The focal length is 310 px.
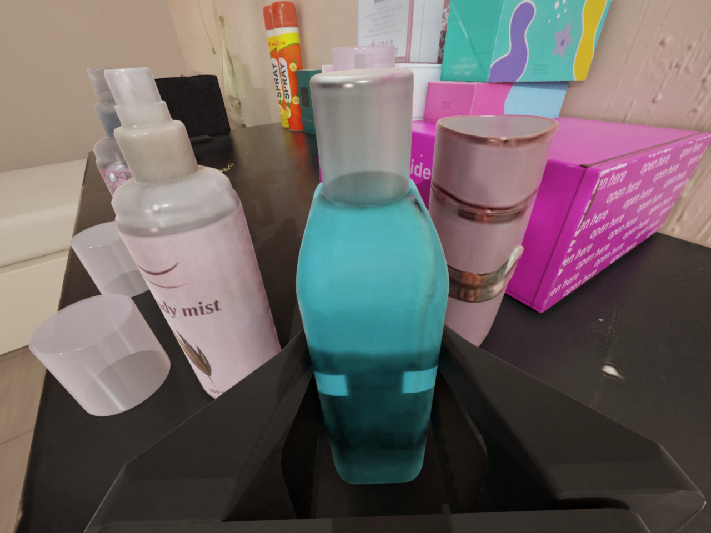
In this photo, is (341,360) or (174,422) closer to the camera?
(341,360)

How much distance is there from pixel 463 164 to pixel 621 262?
0.830 ft

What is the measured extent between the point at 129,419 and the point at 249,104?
4.404 feet

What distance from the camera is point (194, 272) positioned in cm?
13.3

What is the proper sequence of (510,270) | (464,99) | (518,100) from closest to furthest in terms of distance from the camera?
(510,270) → (464,99) → (518,100)

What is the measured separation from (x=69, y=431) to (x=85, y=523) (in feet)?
0.198

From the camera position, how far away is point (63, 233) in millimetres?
1235

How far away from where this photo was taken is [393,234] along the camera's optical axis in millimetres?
63

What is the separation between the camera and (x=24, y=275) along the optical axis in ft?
3.930

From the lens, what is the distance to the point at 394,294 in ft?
0.203

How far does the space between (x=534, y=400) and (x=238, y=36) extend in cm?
142.1

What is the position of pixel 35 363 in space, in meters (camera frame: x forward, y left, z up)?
(1.259, 1.302, -0.395)

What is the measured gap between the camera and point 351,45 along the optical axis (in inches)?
24.78

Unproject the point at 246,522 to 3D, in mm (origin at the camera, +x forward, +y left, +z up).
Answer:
(38, 13, -31)

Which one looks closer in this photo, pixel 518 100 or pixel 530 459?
pixel 530 459

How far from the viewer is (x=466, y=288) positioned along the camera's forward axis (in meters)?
0.171

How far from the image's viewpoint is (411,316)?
64 millimetres
